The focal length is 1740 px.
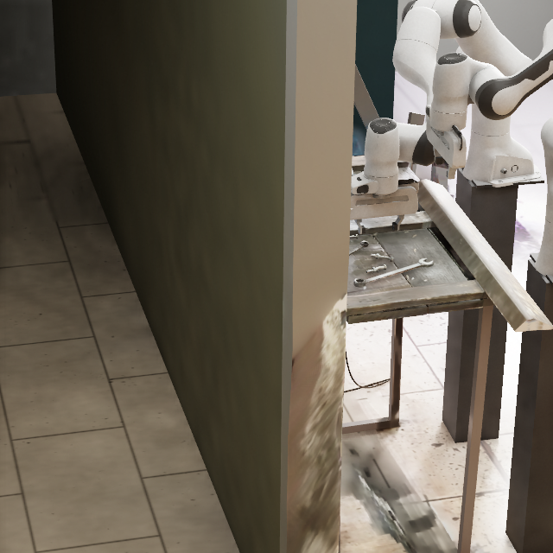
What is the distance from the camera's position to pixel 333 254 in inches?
154.97

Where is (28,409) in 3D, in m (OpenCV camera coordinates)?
(-0.784, 0.419, 5.492)

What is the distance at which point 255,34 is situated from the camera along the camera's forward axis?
3.995m

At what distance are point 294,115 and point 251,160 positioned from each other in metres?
0.443

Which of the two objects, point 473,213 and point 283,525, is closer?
point 283,525

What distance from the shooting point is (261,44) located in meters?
3.947

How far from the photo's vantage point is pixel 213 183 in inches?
182.81

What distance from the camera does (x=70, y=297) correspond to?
20.258 ft

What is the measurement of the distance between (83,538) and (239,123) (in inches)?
53.00

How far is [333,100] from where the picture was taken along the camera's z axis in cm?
376.5

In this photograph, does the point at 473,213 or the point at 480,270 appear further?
the point at 473,213

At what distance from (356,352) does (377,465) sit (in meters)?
0.689

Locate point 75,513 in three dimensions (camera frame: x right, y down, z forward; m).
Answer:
(-0.575, 0.679, 4.981)

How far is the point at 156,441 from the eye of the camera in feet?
17.495

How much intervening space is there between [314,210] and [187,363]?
5.120ft

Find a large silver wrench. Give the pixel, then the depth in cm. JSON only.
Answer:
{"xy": [360, 282], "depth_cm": 437.0}

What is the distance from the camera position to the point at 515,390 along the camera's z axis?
5.627 metres

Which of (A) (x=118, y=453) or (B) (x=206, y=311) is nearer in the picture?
(B) (x=206, y=311)

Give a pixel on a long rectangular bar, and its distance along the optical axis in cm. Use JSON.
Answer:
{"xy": [442, 216], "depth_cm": 465.9}
